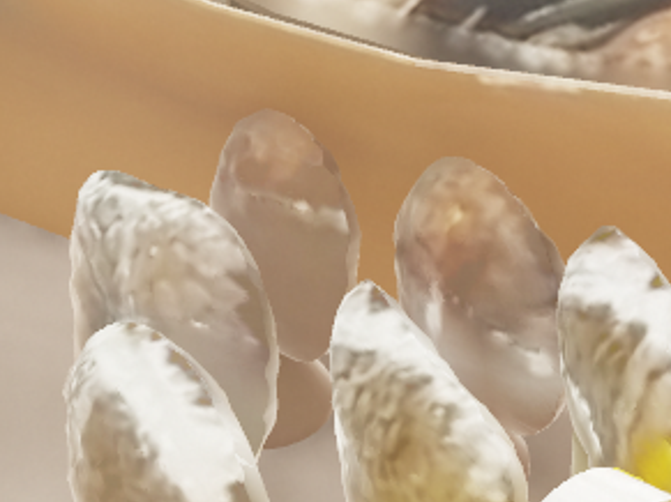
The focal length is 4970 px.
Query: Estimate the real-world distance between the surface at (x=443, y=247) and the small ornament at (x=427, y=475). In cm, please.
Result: 9 cm
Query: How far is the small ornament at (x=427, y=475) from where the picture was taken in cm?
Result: 139 cm
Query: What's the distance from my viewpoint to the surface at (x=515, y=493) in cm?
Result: 138 cm
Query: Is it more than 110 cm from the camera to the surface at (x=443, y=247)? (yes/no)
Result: yes
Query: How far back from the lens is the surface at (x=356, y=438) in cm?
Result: 141 cm
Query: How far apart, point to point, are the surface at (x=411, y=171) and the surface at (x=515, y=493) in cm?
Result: 14 cm
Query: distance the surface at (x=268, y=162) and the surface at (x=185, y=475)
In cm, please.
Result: 12 cm
